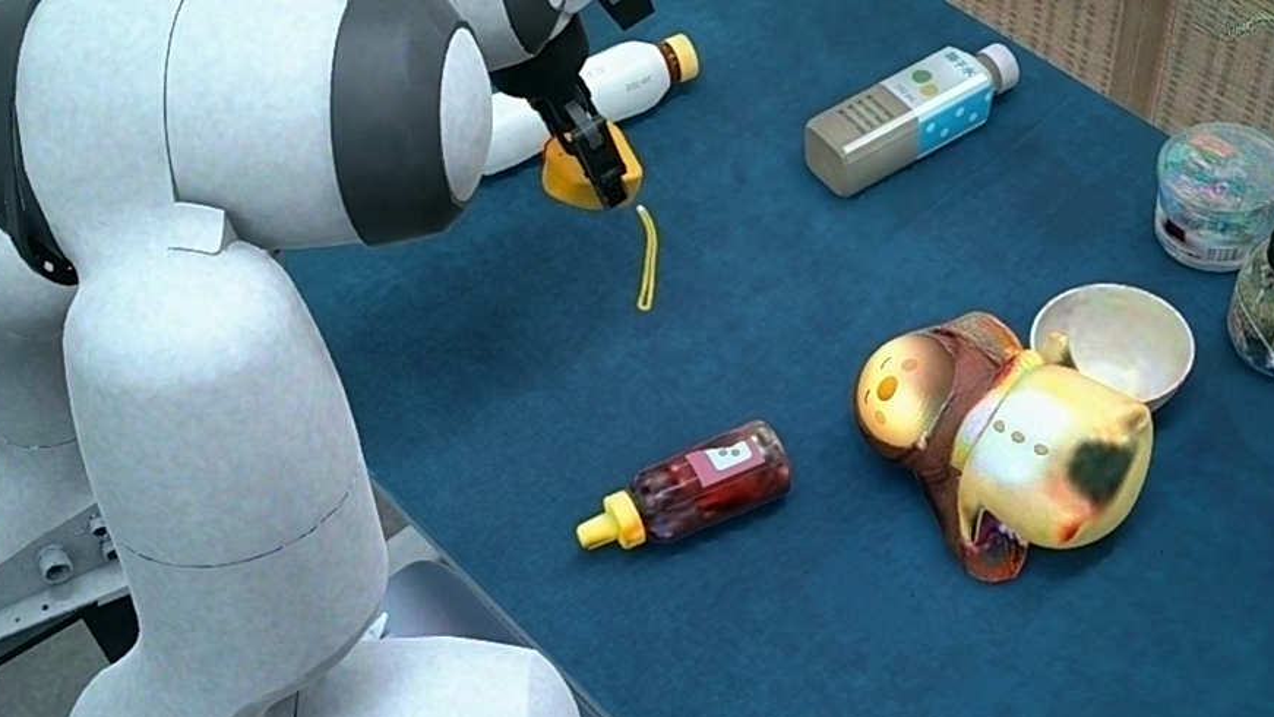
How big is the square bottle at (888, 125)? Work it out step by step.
Real size: about 18.4 cm
Opposite edges: (810, 168), (996, 67)
Apparent size = sqrt((996 - 810)^2 + (168 - 67)^2) = 212 px
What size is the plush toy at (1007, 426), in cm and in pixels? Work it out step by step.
Real size: about 19.3 cm
Opposite edges: (932, 326), (1093, 540)
Apparent size = sqrt((1093 - 932)^2 + (540 - 326)^2) = 268 px
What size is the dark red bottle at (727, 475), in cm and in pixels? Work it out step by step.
Real size: about 11.8 cm
Opposite edges: (637, 514), (785, 451)
Apparent size = sqrt((785 - 637)^2 + (514 - 451)^2) = 161 px
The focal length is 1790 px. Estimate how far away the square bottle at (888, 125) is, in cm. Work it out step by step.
Depth = focal length * real size / apparent size = 1790 * 18.4 / 212 = 155.4 cm
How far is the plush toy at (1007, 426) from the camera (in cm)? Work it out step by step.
Depth = focal length * real size / apparent size = 1790 * 19.3 / 268 = 128.9 cm
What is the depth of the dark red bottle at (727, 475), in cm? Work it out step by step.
Depth = focal length * real size / apparent size = 1790 * 11.8 / 161 = 131.2 cm
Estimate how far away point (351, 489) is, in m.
0.734
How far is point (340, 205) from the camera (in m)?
0.682
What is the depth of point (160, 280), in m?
0.667
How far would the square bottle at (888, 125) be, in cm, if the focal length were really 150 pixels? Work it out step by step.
Depth = focal length * real size / apparent size = 150 * 18.4 / 212 = 13.0 cm
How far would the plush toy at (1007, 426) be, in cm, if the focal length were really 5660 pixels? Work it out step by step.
Depth = focal length * real size / apparent size = 5660 * 19.3 / 268 = 407.6 cm
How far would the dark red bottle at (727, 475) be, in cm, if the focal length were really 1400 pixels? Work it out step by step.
Depth = focal length * real size / apparent size = 1400 * 11.8 / 161 = 102.6 cm
